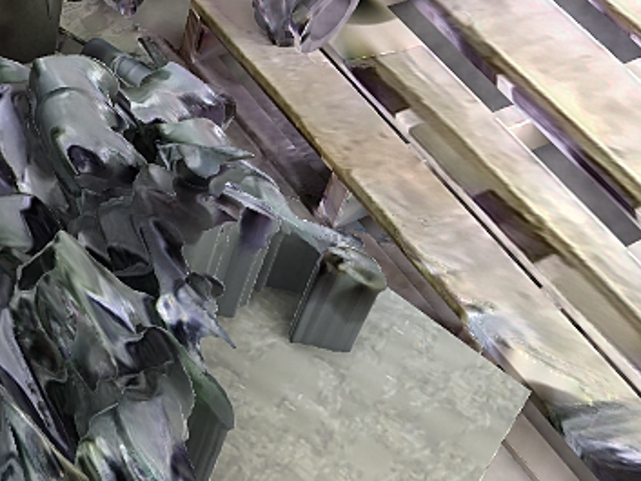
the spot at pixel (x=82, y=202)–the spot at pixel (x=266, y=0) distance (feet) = 2.0
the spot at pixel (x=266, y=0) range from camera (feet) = 6.0
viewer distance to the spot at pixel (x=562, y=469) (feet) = 5.4
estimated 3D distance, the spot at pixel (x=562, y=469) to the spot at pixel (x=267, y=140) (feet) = 2.1
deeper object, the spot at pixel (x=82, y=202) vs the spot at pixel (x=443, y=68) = spot at pixel (x=443, y=68)
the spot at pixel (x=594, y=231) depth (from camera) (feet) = 5.9
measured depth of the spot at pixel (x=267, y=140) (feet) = 6.3
